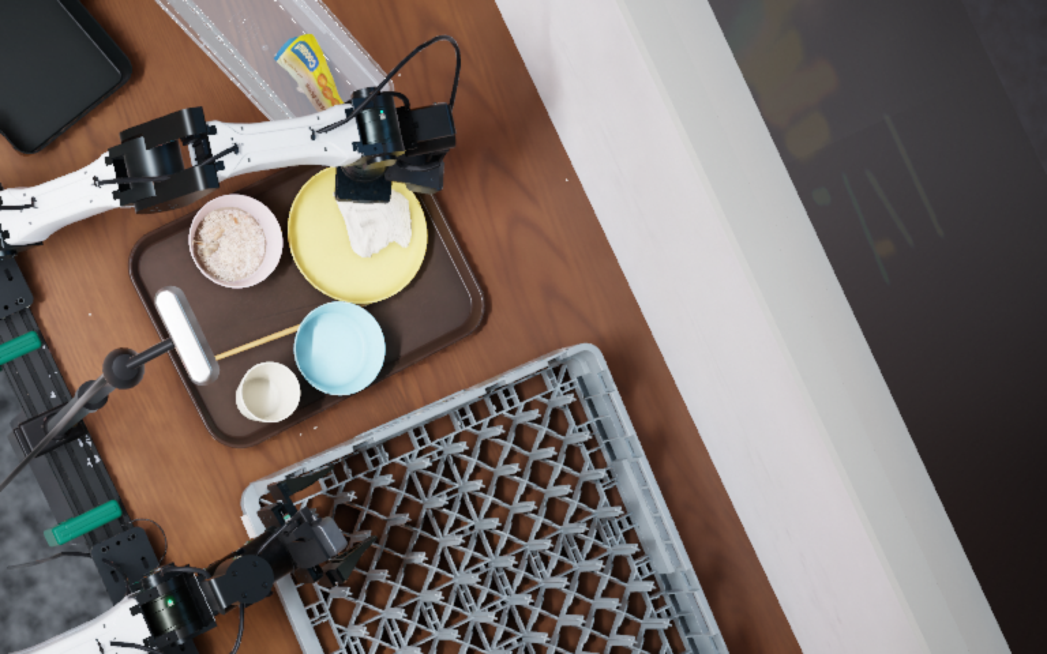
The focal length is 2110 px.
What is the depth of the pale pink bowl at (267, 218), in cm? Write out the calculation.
Real size ≈ 11.7 cm
Opposite edges: (189, 241), (282, 241)
Size in the image = 282 - 189 = 93 px
Depth = focal length · real size / size in the image = 2110 · 11.7 / 93 = 265.5 cm
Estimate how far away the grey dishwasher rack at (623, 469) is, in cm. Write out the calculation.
Real size ≈ 51.1 cm
Opposite edges: (299, 646), (661, 493)
Size in the image = √((661 - 299)² + (646 - 493)²) = 393 px
Depth = focal length · real size / size in the image = 2110 · 51.1 / 393 = 274.4 cm
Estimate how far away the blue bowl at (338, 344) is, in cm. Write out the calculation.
Real size ≈ 11.9 cm
Opposite edges: (339, 301), (339, 394)
Size in the image = 394 - 301 = 93 px
Depth = focal length · real size / size in the image = 2110 · 11.9 / 93 = 270.0 cm
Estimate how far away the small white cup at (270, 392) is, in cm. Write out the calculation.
Real size ≈ 7.8 cm
Opposite edges: (236, 392), (299, 392)
Size in the image = 299 - 236 = 63 px
Depth = focal length · real size / size in the image = 2110 · 7.8 / 63 = 261.2 cm
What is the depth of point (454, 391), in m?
2.771
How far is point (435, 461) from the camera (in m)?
2.752
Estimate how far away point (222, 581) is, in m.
2.349
